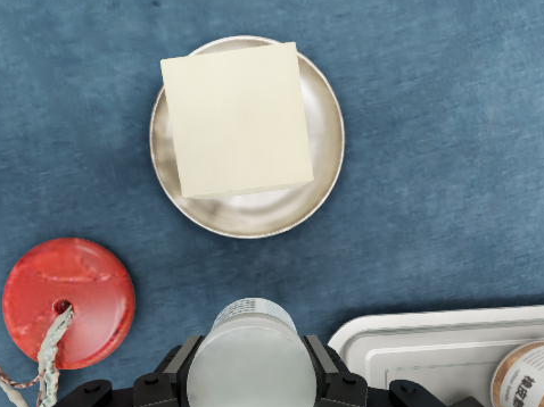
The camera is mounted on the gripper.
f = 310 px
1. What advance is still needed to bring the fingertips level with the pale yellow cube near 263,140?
~2.3 cm
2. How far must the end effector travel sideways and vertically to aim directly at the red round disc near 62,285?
Left by 14.0 cm, up by 1.5 cm
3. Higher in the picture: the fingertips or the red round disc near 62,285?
The red round disc near 62,285
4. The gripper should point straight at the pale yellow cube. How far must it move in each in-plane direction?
Right by 0.5 cm, up by 10.7 cm
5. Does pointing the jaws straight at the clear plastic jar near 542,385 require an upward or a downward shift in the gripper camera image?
Down
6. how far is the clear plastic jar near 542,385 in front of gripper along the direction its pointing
~5.5 cm
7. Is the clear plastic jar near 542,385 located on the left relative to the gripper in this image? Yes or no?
No
